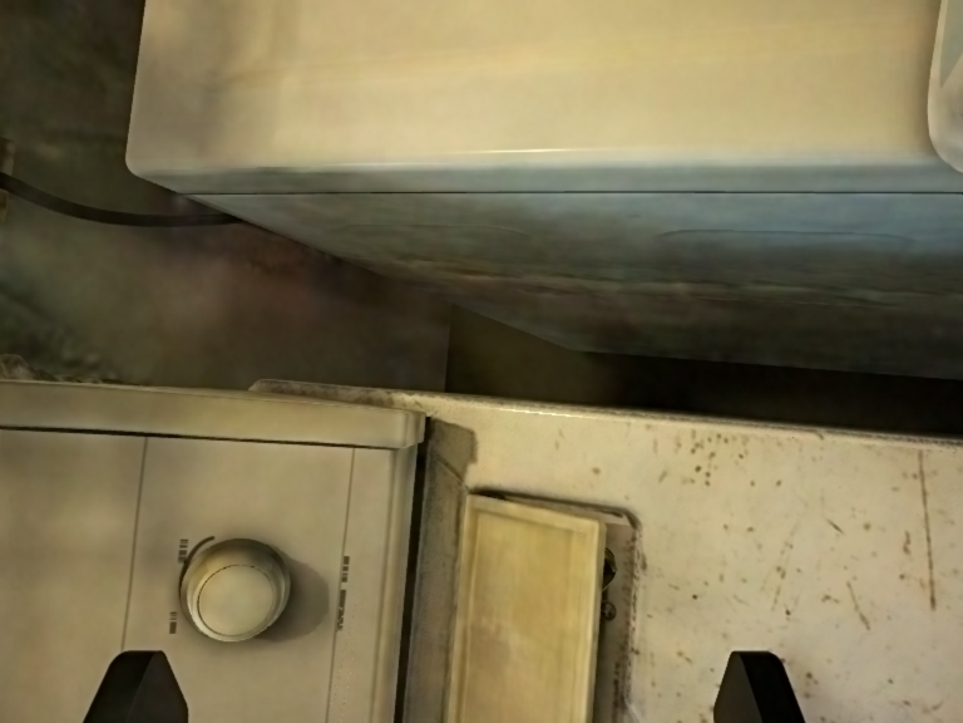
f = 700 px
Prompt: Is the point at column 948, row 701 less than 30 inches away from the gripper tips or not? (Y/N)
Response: Y

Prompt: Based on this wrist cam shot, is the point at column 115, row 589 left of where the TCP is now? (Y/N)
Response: Y

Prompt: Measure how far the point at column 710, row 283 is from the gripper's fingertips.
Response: Something like 43.0 centimeters.

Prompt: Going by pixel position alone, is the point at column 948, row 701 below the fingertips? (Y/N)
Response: Y.

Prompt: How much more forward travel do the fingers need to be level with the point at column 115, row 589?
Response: 10.7 centimeters.

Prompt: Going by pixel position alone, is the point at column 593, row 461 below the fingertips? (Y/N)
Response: N.

